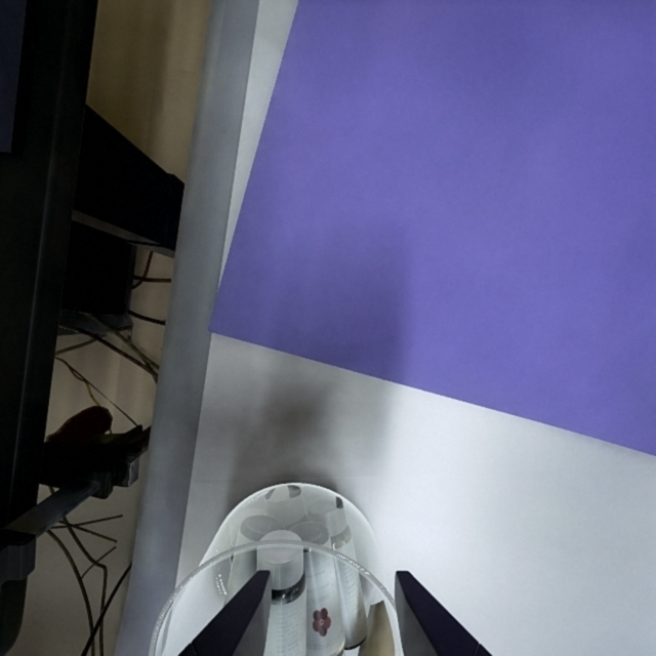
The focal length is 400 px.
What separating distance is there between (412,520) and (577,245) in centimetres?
19.2

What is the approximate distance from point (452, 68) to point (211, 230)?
0.170 m

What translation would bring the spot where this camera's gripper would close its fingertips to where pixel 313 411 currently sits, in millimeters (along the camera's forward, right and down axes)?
(117, -11, -28)

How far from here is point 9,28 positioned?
0.190 m

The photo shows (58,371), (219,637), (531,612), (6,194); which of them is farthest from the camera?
(58,371)

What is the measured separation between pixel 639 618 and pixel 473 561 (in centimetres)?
10.9

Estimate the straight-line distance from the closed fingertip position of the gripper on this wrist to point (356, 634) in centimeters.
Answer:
13.0

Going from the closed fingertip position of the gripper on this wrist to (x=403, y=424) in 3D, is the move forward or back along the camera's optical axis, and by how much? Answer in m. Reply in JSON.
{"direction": "forward", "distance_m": 0.117}

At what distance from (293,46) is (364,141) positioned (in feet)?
0.223

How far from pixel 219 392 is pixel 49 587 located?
1.145m

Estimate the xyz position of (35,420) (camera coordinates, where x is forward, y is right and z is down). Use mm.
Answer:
(230, -169, 53)

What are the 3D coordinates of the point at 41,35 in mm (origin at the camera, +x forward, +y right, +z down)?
(215, -154, -157)

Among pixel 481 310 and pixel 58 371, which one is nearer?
pixel 481 310

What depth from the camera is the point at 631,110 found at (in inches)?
9.15

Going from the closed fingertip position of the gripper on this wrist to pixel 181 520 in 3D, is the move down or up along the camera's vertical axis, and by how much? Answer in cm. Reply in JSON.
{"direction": "down", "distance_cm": 3.9}

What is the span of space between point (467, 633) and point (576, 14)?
308 millimetres

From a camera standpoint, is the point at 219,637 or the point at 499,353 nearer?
the point at 219,637

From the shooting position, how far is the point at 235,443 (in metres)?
0.242

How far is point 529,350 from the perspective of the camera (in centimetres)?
23.8

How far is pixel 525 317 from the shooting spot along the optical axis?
237mm

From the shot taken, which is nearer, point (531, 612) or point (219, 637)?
point (219, 637)

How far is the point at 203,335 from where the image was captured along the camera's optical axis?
241 mm

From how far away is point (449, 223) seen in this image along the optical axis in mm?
235

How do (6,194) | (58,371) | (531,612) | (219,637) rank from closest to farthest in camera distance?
(219,637), (6,194), (531,612), (58,371)

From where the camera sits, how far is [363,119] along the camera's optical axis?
0.233 meters

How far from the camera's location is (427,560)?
9.63 inches

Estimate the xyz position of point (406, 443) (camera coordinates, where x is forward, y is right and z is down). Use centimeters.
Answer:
(24.2, 4.8, 7.0)
